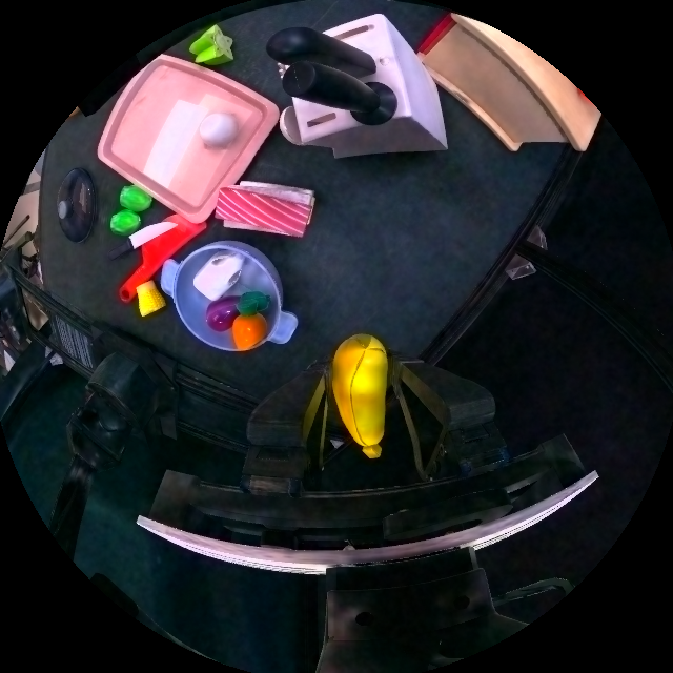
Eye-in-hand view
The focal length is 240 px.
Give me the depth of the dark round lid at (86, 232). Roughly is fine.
about 0.18 m
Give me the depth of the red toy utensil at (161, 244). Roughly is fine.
about 0.22 m
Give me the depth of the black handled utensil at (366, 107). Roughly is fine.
about 0.07 m
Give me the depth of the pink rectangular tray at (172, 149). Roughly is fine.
about 0.16 m
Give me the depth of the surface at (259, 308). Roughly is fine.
about 0.25 m
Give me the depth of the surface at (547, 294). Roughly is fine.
about 0.19 m
